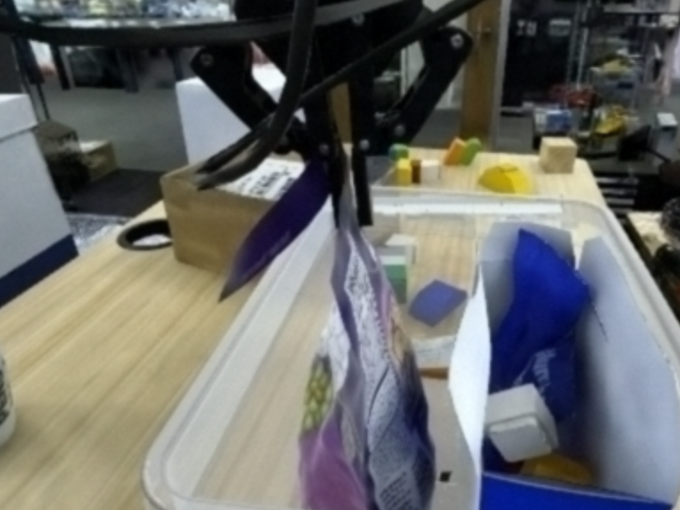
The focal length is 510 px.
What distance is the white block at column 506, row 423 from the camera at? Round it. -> 11 in
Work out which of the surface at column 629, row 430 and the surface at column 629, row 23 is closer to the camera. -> the surface at column 629, row 430
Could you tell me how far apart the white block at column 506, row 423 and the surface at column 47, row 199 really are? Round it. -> 36 in
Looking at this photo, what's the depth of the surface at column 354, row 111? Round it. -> 9 in
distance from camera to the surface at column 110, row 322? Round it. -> 22 in
